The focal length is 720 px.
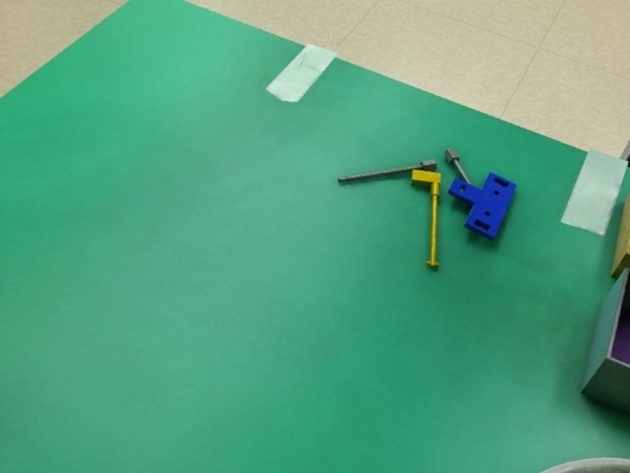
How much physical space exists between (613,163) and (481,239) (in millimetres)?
228

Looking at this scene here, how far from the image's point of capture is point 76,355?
2.128 feet

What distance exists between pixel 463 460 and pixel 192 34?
2.167 ft

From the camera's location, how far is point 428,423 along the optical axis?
63.3 cm

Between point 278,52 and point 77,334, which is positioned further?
point 278,52

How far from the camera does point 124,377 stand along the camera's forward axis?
63.8 centimetres

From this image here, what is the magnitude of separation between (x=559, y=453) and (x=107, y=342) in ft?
1.35

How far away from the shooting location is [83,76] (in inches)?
35.61

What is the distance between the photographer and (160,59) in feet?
3.08

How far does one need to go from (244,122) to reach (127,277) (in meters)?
0.26

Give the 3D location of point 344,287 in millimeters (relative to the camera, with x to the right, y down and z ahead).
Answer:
(30, 51, 723)

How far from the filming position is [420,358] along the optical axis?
2.217 feet

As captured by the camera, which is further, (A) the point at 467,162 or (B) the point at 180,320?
(A) the point at 467,162

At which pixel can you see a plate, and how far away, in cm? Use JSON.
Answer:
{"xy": [491, 192], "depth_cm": 81.2}

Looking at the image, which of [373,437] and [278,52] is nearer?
[373,437]

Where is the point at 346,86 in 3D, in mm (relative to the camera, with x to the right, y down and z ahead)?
(41, -194, 935)

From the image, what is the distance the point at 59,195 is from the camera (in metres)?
0.77

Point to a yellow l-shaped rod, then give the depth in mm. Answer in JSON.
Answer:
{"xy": [422, 178], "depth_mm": 819}

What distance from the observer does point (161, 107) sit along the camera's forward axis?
0.88 m
